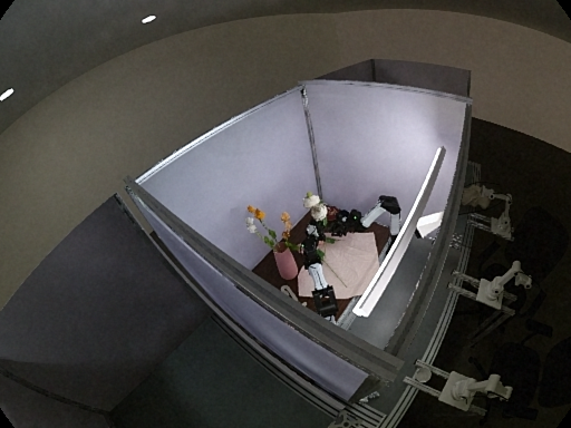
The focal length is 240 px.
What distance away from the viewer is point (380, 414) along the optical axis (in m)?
0.803

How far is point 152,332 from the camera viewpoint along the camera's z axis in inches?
45.20

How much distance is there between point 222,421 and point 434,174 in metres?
1.581

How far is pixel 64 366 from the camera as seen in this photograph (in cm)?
69.0

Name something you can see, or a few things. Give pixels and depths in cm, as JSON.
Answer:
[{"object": "pink vase", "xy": [287, 270], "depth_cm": 145.4}, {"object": "white peony spray", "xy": [310, 202], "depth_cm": 117.1}, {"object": "peach poppy spray", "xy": [288, 224], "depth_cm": 129.5}]

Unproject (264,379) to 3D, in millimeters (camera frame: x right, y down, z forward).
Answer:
(-112, 897, 1070)

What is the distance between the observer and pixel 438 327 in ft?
3.437

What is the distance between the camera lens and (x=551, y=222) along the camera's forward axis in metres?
0.888

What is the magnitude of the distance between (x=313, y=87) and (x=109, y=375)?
226.6 cm

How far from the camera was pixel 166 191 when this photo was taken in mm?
1011

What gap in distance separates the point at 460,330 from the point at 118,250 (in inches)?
101.17

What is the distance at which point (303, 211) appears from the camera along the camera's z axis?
6.433 ft

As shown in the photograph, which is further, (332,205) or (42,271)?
(332,205)

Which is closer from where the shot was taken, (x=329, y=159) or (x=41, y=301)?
(x=41, y=301)

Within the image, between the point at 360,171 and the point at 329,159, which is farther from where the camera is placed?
the point at 329,159

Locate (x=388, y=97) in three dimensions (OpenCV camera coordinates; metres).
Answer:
(0.572, -0.647, 1.126)

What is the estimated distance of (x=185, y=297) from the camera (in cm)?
128.8

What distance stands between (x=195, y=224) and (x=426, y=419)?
7.151 feet
